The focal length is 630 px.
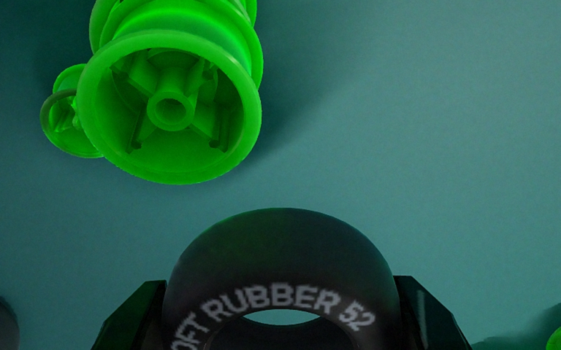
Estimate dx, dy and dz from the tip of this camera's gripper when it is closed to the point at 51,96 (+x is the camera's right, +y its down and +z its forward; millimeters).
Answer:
(-54, -44, 5)

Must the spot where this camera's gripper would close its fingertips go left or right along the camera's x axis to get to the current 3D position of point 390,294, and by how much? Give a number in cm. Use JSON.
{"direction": "right", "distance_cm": 2.1}

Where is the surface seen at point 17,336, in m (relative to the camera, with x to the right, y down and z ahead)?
(-0.088, 0.054, 0.214)

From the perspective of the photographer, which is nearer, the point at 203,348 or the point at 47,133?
the point at 203,348

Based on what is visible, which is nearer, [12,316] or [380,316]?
[380,316]

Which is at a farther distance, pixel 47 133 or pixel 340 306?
pixel 47 133

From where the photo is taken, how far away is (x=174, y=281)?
0.125 metres

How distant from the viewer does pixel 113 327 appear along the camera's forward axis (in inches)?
4.73

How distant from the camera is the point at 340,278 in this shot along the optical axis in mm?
116

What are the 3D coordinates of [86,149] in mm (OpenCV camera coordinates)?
(-49, -6, 159)

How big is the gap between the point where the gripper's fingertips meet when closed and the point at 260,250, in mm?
29

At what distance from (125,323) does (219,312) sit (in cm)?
1.9

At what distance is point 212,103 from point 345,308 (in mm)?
49

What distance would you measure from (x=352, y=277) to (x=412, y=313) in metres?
0.016

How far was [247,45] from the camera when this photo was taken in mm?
129

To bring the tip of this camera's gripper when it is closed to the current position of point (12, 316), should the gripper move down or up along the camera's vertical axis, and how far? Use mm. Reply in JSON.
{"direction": "down", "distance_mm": 22}

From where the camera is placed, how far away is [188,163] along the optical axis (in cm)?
12.8

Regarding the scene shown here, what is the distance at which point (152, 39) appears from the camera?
0.352ft

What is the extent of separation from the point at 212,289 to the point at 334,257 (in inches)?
0.91

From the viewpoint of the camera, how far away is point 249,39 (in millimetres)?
128

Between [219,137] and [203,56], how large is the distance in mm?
19

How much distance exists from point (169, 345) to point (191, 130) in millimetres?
45

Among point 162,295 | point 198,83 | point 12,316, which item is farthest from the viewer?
point 12,316

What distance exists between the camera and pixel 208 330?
0.120 m

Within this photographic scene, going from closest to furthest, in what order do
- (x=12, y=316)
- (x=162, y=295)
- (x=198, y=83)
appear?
(x=198, y=83)
(x=162, y=295)
(x=12, y=316)

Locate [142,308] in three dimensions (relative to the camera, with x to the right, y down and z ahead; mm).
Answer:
(-28, 27, 128)

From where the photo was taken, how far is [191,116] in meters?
0.118
